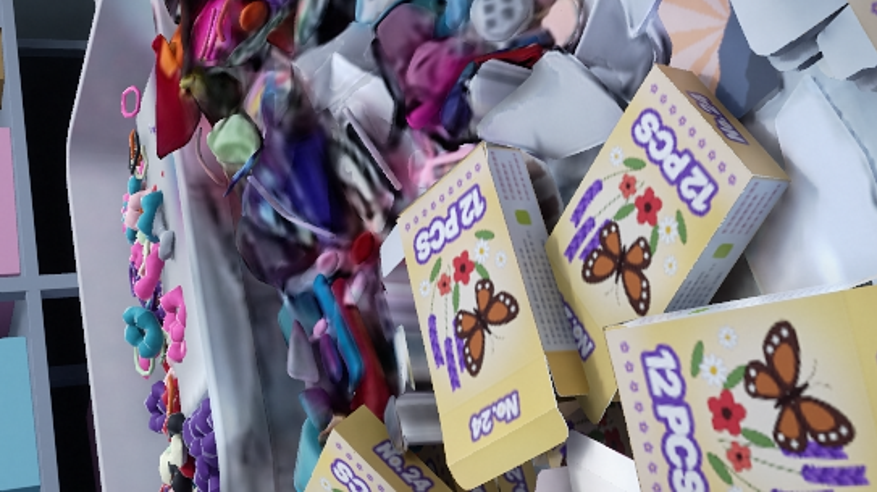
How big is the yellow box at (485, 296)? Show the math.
Actual size ~ 12.0 cm
Endpoints: (453, 166), (527, 461)
Size in pixels = sqrt((527 - 453)**2 + (461 - 166)**2) = 304 px
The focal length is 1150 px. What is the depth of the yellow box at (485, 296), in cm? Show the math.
Depth = focal length * actual size / size in pixels = 1150 * 12.0 / 304 = 45.4 cm
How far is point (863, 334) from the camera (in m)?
0.32
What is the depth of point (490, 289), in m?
0.45
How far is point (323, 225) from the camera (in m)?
0.57
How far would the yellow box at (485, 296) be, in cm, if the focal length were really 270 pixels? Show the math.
Depth = focal length * actual size / size in pixels = 270 * 12.0 / 304 = 10.7 cm
